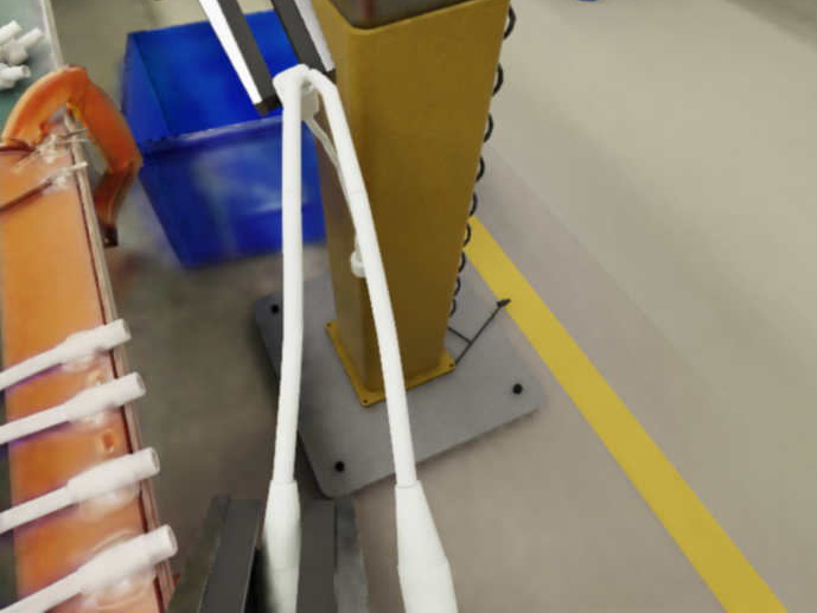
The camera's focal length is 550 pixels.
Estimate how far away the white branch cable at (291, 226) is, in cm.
14.6
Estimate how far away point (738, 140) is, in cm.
141.3
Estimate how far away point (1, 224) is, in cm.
35.4
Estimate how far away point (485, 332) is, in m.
1.092
